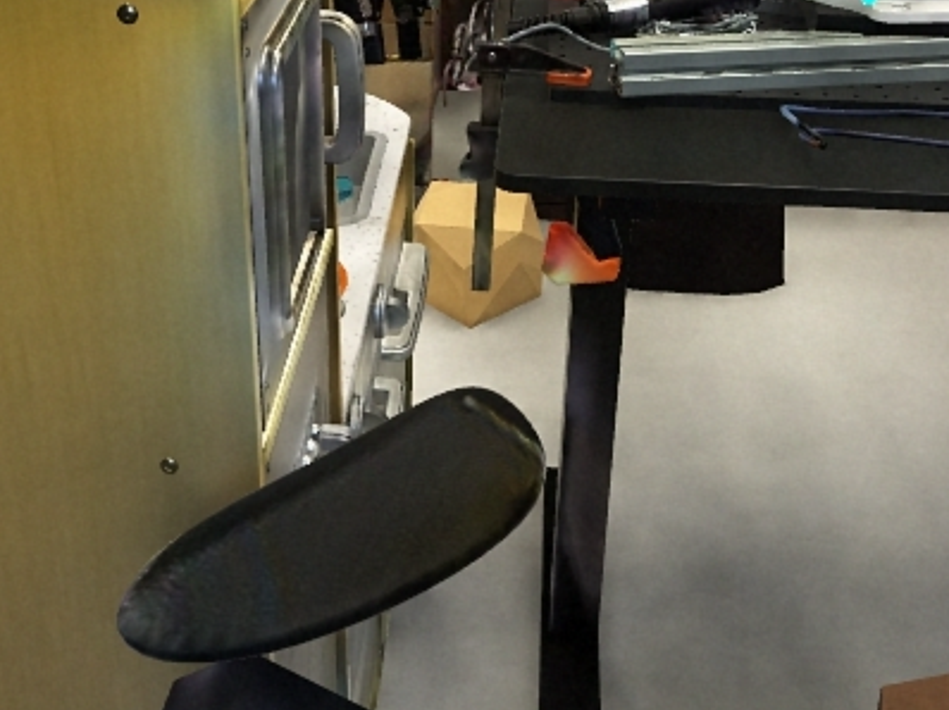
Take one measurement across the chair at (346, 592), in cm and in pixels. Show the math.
Physical size ≈ 18.4 cm
Opposite edges: (171, 686), (543, 487)
Size in the image = √((543 − 171)² + (686 − 487)²) = 422 px
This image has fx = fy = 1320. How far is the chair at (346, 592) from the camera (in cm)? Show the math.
Depth = focal length × physical size ÷ size in the image = 1320 × 18.4 ÷ 422 = 57.6 cm
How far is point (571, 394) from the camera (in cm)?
140.1
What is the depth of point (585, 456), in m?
1.431
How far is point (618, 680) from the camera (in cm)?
154.3
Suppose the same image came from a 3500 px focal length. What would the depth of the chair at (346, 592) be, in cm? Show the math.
Depth = focal length × physical size ÷ size in the image = 3500 × 18.4 ÷ 422 = 152.6 cm
